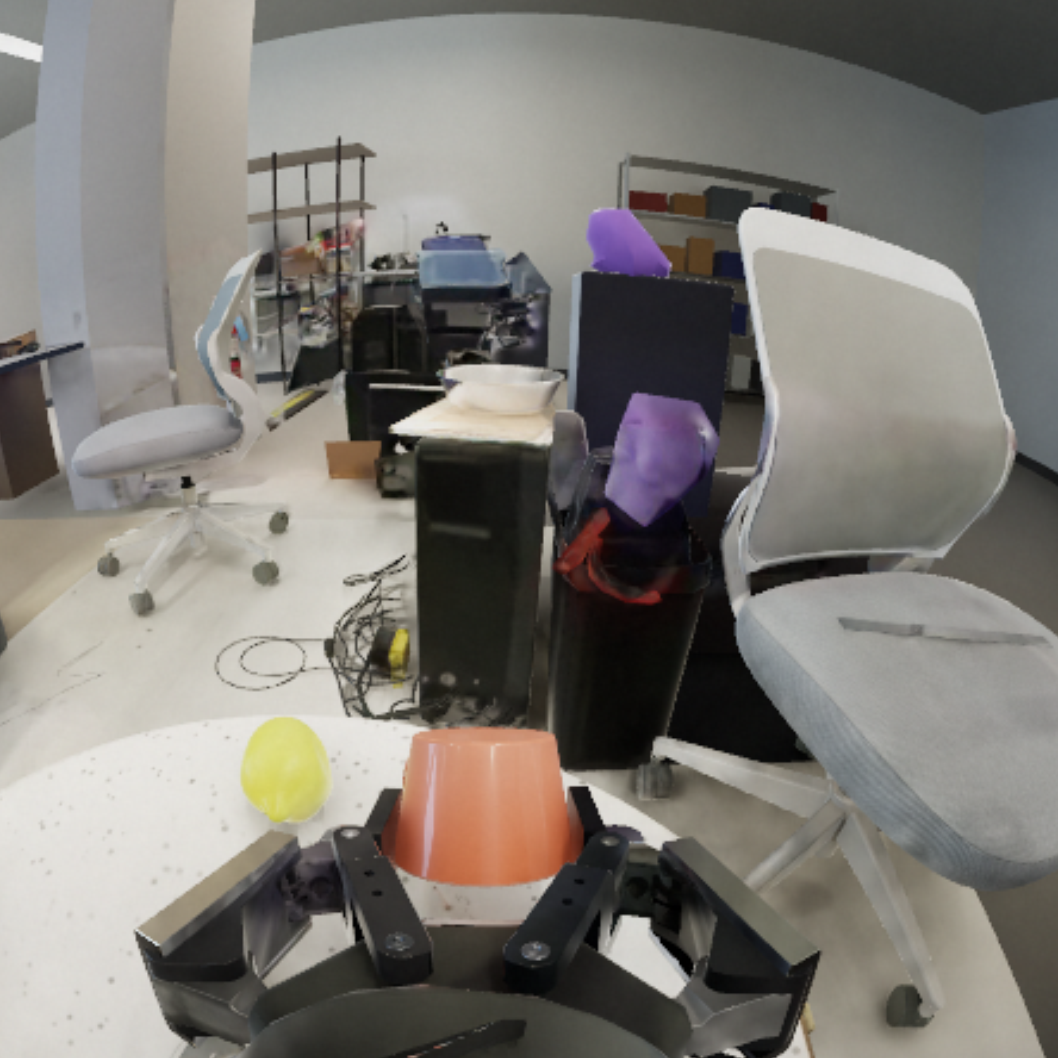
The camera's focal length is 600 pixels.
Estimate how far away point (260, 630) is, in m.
1.375
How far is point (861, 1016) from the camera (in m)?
0.560
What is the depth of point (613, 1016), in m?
0.087
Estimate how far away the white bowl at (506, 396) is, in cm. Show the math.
True span ≈ 19.0 cm
Edges: (443, 388), (557, 388)
Span in the image = 557 - 443 = 114 px
Distance = focal length × true span / span in the image = 600 × 19.0 / 114 = 100.0 cm
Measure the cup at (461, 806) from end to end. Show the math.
True span ≈ 5.0 cm
Edges: (400, 806), (567, 806)
Span in the image = 567 - 400 = 167 px
